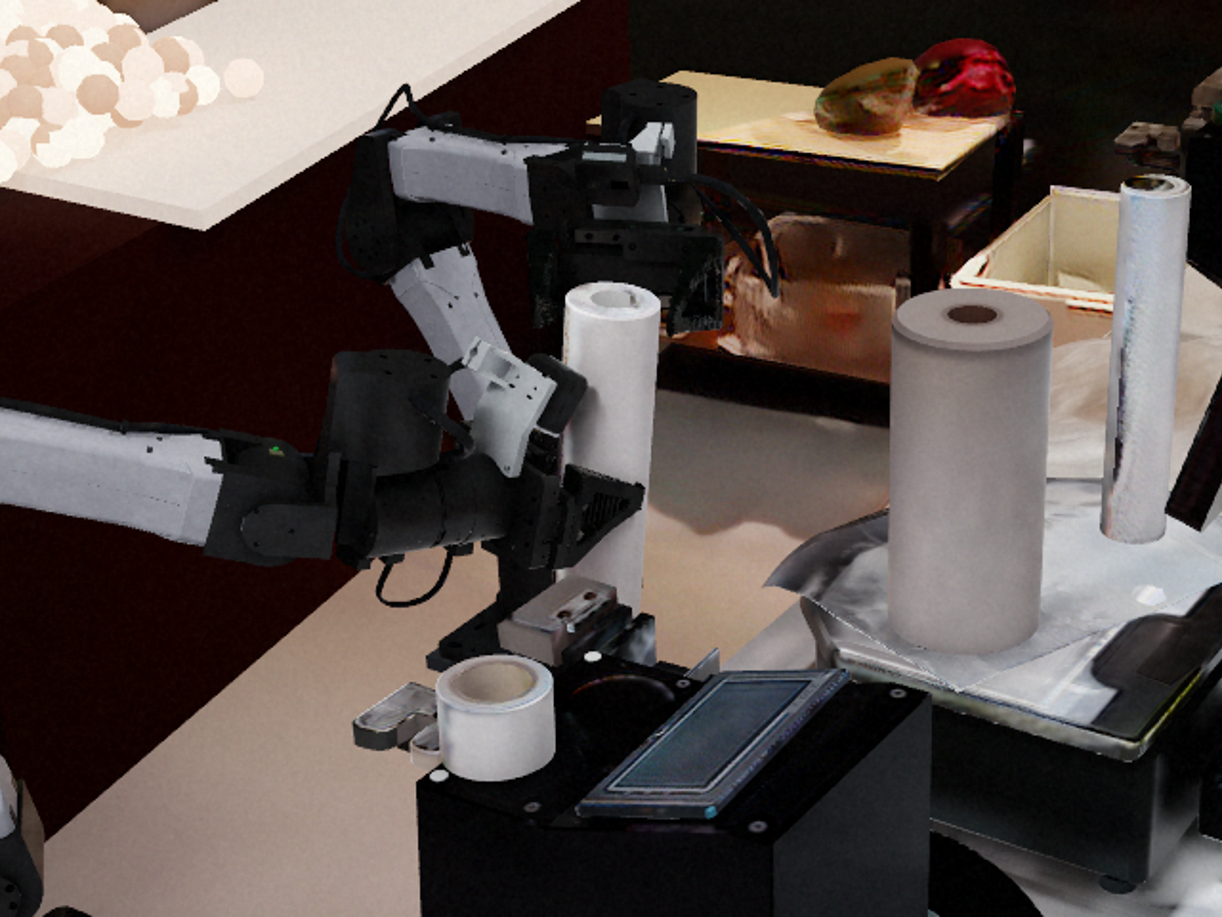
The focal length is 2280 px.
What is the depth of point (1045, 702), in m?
1.65
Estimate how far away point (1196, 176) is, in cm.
208.2
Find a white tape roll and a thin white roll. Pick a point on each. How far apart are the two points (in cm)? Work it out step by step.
White tape roll: at (516, 738), depth ≈ 114.5 cm
Thin white roll: at (1156, 333), depth ≈ 177.5 cm
Gap in the image plane ≈ 51.1 cm
Depth gap = 177.5 - 114.5 = 63.0 cm
Distance = √(gap in the image plane² + depth gap²) = √(51.1² + 63.0²) = 81.1 cm
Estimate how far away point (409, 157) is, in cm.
185.7
